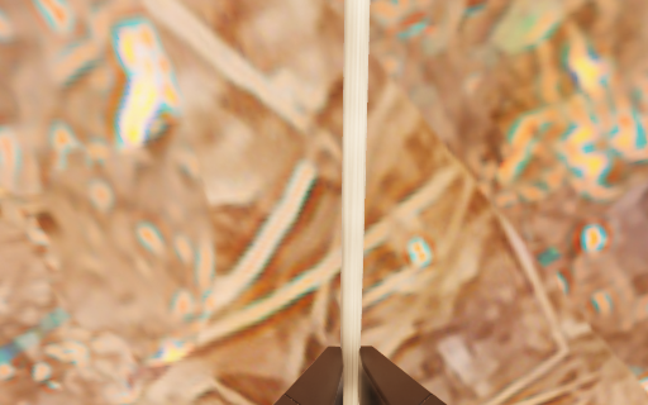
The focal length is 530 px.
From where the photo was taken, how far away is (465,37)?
0.16 m

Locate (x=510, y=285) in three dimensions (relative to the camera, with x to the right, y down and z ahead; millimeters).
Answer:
(66, 29, 189)

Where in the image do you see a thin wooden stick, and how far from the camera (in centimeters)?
(357, 85), 11.5 centimeters

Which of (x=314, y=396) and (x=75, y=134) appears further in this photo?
(x=75, y=134)

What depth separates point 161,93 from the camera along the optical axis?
165 millimetres

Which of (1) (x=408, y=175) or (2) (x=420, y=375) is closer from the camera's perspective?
(1) (x=408, y=175)

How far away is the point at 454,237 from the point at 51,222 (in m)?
0.14

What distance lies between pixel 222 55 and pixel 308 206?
0.05 m

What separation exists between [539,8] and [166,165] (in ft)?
0.41

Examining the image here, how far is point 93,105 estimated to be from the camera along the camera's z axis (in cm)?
16.6

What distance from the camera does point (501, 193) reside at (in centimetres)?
17.7

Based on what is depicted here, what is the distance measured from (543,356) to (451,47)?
11.9cm

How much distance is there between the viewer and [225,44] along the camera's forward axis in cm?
16.0

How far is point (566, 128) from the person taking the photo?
0.17m

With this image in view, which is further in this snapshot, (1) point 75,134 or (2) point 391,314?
(2) point 391,314

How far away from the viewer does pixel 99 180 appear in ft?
0.57

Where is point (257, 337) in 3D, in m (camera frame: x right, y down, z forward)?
(-0.024, 0.048, 0.191)

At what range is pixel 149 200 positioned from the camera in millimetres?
176
